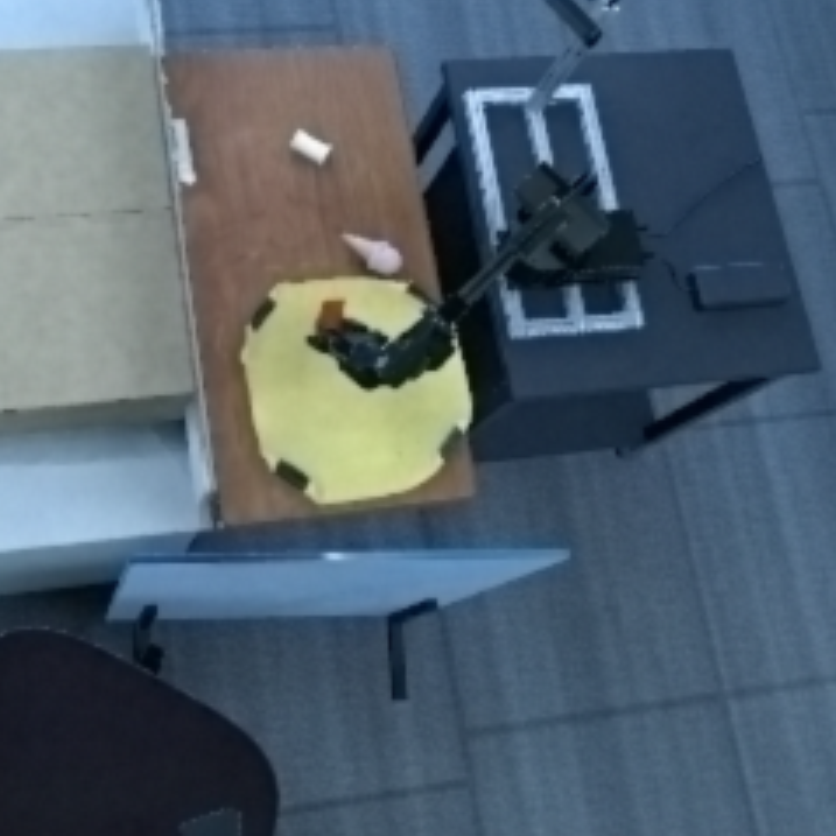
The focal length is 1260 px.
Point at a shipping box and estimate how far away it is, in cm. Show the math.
Pixel: (71, 323)
Endpoints: (5, 49), (42, 433)
Size in pixels = sqrt((42 - 5)^2 + (433 - 49)^2) = 386 px
True size ≈ 51.7 cm
Depth = focal length * true size / size in pixels = 1260 * 51.7 / 386 = 168.8 cm
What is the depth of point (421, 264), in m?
1.72
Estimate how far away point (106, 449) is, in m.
1.68
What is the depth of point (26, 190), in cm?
163.5
